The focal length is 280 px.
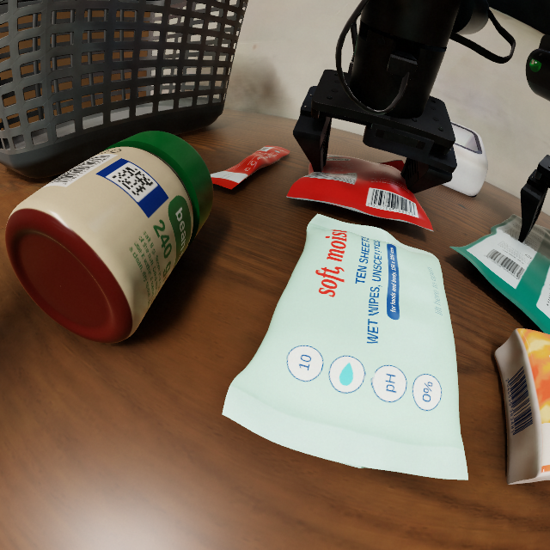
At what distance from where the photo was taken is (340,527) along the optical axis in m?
0.061

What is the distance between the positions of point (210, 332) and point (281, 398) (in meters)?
0.049

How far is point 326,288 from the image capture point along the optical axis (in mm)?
112

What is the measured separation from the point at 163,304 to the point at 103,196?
2.45 inches

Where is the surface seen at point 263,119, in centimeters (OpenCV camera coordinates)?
(-2.5, -32.9, 54.0)

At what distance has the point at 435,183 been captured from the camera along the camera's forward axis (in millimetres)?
185

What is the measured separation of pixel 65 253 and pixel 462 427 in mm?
158

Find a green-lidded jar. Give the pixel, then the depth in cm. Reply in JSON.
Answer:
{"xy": [96, 210], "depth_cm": 7.1}

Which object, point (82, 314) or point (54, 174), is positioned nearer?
point (82, 314)

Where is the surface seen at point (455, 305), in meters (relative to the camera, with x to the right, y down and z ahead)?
(0.109, 0.018, 0.147)

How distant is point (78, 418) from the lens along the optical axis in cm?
7.6

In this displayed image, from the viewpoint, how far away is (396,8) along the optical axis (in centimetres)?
9.2

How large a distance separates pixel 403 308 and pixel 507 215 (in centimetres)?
37.7

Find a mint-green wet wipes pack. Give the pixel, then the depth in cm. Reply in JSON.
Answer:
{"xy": [341, 326], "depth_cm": 9.7}

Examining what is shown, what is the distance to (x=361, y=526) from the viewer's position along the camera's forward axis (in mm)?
61

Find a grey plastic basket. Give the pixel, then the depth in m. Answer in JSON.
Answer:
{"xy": [40, 144], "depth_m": 0.188}

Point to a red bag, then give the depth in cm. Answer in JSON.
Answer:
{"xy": [367, 190], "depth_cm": 20.7}

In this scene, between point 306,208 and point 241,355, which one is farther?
point 306,208

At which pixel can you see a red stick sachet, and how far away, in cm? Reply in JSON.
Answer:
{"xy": [271, 155], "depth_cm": 29.3}

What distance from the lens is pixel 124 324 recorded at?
0.084 m

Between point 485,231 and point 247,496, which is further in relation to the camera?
point 485,231

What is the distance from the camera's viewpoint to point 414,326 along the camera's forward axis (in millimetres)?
97
